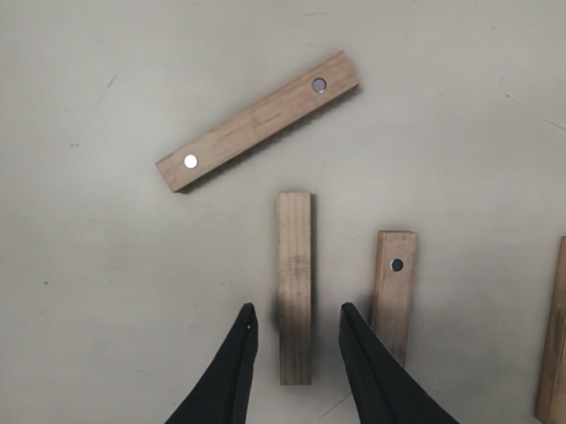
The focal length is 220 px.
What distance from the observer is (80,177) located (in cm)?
12.0

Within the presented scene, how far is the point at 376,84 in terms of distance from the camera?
0.370 ft

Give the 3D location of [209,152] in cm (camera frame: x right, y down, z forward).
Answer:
(-3.7, -3.1, 11.0)

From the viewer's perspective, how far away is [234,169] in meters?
0.118

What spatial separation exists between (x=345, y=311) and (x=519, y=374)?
0.125m

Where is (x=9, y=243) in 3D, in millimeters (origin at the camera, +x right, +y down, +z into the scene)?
(-157, 18, 125)

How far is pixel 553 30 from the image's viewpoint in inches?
4.28

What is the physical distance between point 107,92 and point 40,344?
0.154m

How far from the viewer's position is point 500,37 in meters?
0.109

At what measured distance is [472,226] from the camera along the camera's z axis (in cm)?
11.9

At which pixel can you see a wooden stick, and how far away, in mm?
[320, 80], 106 mm

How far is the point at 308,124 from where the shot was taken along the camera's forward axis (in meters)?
0.115

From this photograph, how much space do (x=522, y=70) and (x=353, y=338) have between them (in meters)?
0.157

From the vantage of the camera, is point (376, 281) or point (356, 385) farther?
point (376, 281)

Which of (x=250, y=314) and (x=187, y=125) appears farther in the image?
(x=187, y=125)

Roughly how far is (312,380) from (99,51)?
0.715 feet

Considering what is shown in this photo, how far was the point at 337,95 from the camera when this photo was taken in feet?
0.350

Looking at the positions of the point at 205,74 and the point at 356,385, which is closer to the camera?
the point at 356,385
